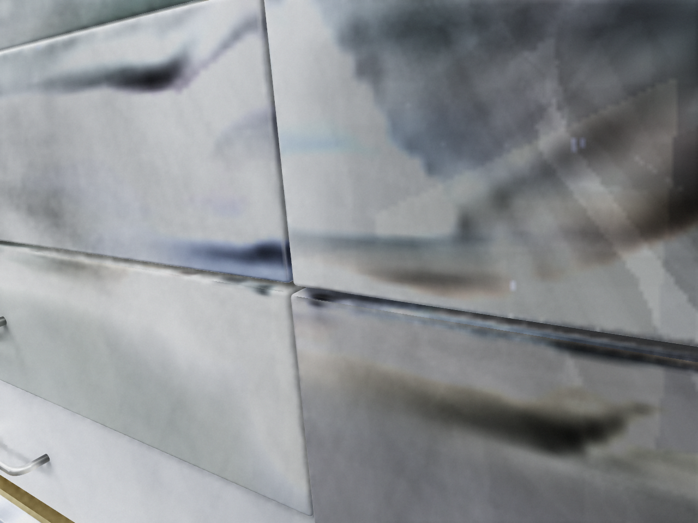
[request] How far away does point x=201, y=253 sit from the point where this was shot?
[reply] 30.5cm.
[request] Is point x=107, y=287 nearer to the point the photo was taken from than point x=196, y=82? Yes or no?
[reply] No.
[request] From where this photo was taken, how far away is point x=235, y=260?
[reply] 29.1cm.
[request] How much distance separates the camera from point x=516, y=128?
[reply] 19.0cm.
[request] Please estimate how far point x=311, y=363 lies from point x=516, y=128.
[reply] 15.1cm.
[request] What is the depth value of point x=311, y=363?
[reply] 27.3cm.
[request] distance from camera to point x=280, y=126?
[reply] 24.8cm.
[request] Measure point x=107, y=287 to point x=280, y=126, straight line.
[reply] 19.5cm.
